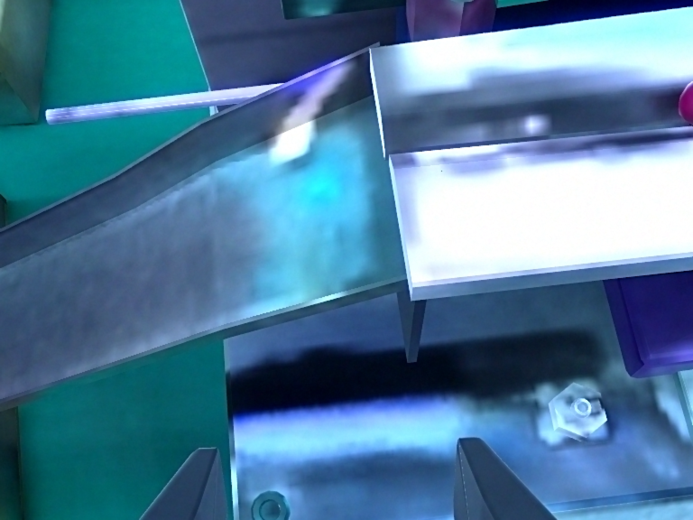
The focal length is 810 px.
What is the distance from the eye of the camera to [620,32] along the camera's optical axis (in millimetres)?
163

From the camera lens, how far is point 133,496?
38.9 cm

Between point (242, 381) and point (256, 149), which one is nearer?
point (256, 149)

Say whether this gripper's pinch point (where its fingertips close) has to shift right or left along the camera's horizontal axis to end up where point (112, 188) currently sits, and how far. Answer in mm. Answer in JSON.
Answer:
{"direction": "left", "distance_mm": 55}

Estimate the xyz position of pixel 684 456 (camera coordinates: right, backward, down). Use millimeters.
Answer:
(103, -247, 60)

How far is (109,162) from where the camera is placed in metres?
0.46

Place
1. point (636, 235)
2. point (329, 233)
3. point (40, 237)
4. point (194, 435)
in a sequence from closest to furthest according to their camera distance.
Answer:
point (636, 235) < point (329, 233) < point (40, 237) < point (194, 435)

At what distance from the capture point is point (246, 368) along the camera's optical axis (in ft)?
0.86

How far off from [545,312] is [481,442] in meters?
0.17

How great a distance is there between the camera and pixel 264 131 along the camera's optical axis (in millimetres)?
184

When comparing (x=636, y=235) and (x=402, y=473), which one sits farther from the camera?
(x=402, y=473)

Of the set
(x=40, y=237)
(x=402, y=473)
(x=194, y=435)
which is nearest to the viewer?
(x=40, y=237)

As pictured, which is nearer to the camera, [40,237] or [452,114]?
[452,114]

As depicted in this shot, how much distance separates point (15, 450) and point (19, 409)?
0.074 ft

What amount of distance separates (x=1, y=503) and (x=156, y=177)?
0.802 ft

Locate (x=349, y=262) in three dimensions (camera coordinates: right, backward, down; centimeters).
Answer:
(0.1, -17.0, 0.0)

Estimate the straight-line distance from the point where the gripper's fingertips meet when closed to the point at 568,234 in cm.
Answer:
6.5

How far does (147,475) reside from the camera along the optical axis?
39.2 centimetres

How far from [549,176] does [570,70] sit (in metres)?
0.02

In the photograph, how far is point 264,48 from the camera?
0.23m

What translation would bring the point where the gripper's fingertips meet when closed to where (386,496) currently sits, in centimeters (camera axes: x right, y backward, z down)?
(1.3, -13.6, 4.3)

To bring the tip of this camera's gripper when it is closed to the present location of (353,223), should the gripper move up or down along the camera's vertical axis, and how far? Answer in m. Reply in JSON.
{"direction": "up", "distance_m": 0.037}

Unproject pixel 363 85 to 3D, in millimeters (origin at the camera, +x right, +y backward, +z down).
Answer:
(4, -177, -38)

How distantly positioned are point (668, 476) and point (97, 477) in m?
0.27

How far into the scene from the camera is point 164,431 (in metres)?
0.40

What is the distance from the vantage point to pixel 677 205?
148mm

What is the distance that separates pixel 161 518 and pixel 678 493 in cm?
20.2
